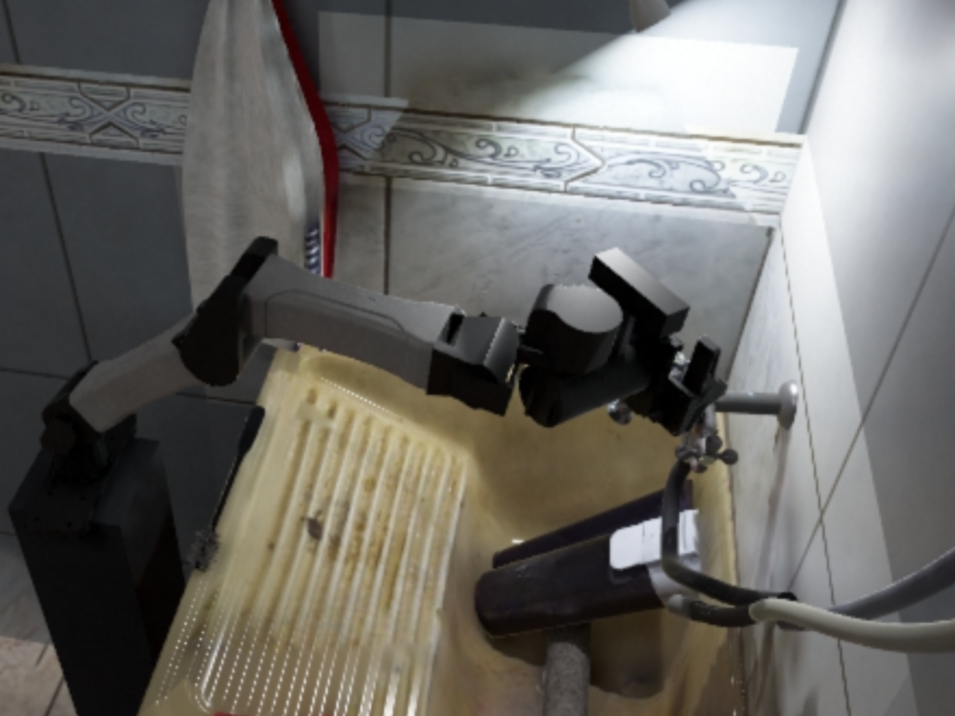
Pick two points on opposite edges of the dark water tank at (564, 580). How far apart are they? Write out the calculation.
Physical size: about 9.7 cm
Edge pixels: (559, 548), (573, 624)
Size in the image = sqrt((573 - 559)^2 + (624 - 548)^2) = 77 px
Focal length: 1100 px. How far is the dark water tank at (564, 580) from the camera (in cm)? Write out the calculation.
Depth = focal length * physical size / size in the image = 1100 * 9.7 / 77 = 138.6 cm
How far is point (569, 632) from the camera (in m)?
1.42
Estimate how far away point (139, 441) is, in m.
1.37
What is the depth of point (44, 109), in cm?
133.3
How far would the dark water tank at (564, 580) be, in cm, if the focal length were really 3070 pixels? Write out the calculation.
Depth = focal length * physical size / size in the image = 3070 * 9.7 / 77 = 386.7 cm
